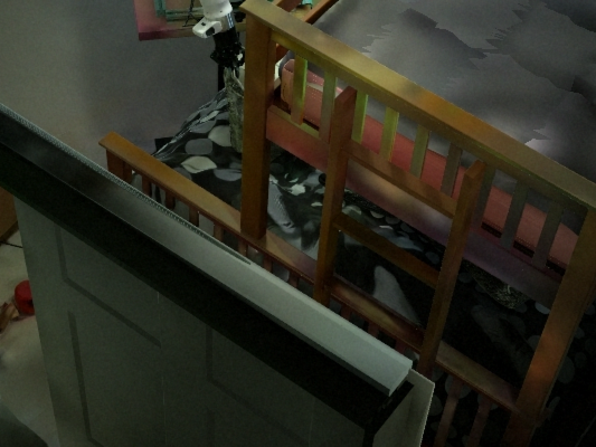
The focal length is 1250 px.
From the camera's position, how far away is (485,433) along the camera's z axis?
12.418 feet

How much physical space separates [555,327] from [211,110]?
5.692 feet

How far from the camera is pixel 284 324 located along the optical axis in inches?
90.11

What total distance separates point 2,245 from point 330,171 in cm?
209.8

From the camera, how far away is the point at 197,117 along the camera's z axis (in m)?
4.480

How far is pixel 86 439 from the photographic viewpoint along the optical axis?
3.293 m

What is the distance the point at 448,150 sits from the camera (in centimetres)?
300.9

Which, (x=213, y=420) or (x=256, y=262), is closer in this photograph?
(x=213, y=420)

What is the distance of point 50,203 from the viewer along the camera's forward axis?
8.052ft

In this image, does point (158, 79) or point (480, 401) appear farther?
point (158, 79)

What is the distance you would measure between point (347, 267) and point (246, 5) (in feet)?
3.496

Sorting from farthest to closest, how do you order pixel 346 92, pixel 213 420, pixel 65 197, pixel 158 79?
1. pixel 158 79
2. pixel 346 92
3. pixel 213 420
4. pixel 65 197

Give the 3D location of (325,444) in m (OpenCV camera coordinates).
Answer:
(0.055, 0.433, 2.452)

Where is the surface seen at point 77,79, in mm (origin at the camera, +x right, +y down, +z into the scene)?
(-962, -628, 5463)

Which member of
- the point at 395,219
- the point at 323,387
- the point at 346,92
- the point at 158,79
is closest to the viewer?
the point at 323,387

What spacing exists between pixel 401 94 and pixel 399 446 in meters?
0.914

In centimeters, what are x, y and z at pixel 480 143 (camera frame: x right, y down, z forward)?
(42.0, -18.4, 288.2)

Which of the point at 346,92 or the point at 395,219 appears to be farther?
the point at 395,219

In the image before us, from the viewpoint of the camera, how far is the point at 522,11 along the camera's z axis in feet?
11.077

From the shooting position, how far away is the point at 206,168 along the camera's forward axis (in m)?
4.124

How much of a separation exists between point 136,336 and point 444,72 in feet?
3.605

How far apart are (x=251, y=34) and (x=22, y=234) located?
824 mm

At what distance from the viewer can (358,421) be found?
2.196 metres
